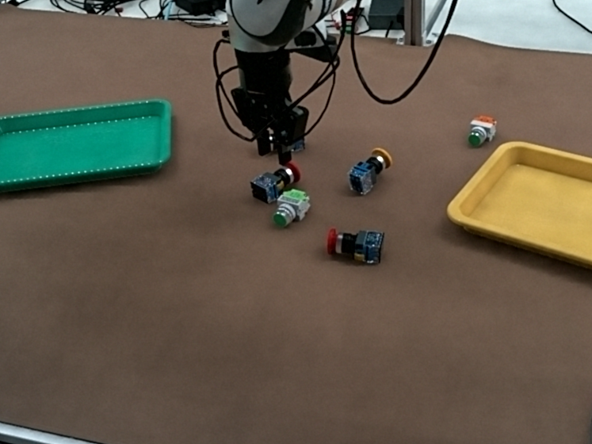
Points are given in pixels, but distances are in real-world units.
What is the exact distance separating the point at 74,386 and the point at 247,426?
221mm

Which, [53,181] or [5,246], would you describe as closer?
[5,246]

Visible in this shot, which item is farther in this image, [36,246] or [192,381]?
[36,246]

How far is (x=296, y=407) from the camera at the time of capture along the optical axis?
878 millimetres

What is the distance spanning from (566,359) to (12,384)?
658 millimetres

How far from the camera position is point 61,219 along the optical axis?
48.59 inches

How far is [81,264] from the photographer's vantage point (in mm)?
1134

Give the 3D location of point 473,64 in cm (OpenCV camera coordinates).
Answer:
(38.0, -33.8, 160.4)

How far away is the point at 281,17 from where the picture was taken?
0.861m

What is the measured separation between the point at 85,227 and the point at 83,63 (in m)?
0.662

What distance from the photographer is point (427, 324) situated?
3.174 feet

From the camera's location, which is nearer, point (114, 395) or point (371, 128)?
point (114, 395)

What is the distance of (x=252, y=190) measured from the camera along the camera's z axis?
1.234 metres

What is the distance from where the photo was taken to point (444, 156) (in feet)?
4.271

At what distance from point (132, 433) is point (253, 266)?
30.3 cm

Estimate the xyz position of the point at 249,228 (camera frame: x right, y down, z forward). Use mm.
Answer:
(-69, 10, 1172)

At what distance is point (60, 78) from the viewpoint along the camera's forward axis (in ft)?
5.523
